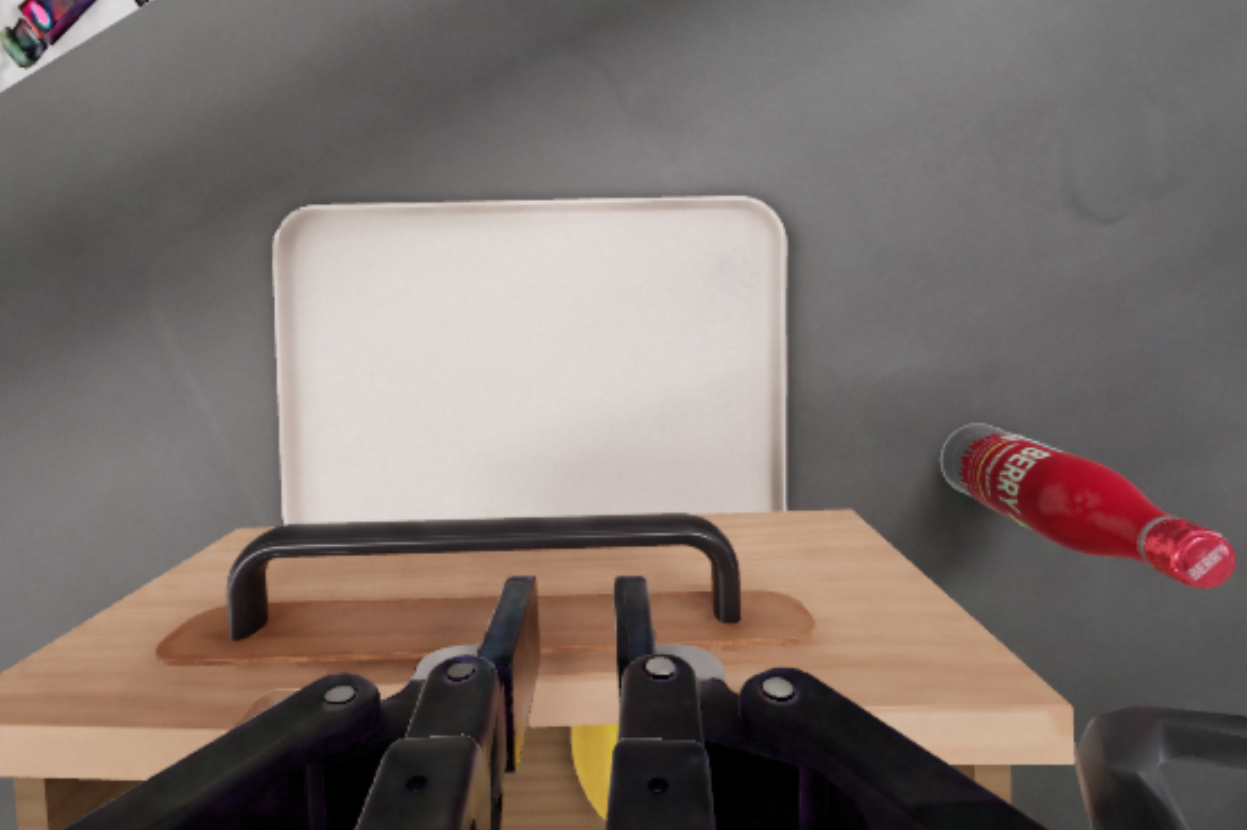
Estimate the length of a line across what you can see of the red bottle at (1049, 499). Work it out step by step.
Physical size ≈ 5.0 cm
Opposite edges: (1035, 533), (1069, 454)
Size in pixels = √((1069 - 1035)² + (533 - 454)²) = 86 px
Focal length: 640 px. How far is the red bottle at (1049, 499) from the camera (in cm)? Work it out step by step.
Distance from the camera = focal length × physical size / size in pixels = 640 × 5.0 / 86 = 37.2 cm
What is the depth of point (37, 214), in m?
0.499
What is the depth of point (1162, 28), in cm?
45.8
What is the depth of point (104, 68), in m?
0.491
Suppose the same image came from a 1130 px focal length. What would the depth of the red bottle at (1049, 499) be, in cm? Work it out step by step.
Distance from the camera = focal length × physical size / size in pixels = 1130 × 5.0 / 86 = 65.7 cm
